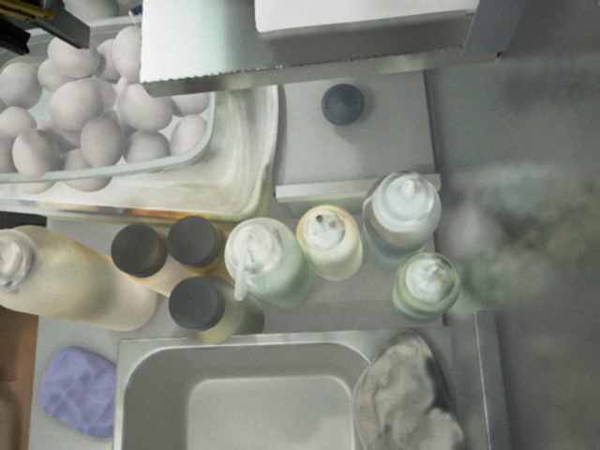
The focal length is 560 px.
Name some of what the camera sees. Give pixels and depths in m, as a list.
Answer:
- grey rag [408,420]: 0.460 m
- large pale yellow bottle [70,290]: 0.489 m
- white egg [39,155]: 0.533 m

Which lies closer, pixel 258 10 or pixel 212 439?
pixel 258 10

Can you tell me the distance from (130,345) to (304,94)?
321 mm

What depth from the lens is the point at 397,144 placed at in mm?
588

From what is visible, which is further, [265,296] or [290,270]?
[265,296]

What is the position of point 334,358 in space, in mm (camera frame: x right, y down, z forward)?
(35, 137, 575)

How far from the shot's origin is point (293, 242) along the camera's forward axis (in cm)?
50.8

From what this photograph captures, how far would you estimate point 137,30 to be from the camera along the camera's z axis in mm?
556

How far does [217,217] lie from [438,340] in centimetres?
24.5

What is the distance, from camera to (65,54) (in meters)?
0.55

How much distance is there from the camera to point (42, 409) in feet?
2.13

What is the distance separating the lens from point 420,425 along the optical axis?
45.9 cm

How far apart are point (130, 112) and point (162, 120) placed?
0.03m

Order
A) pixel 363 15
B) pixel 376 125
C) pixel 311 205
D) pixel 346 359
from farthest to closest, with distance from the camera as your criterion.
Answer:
pixel 311 205 > pixel 376 125 > pixel 346 359 > pixel 363 15

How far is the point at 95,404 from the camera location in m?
0.64

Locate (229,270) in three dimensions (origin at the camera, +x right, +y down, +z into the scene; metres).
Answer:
(-0.064, 0.041, 0.509)

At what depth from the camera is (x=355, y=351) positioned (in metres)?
0.52

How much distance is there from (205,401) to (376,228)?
28.5 cm
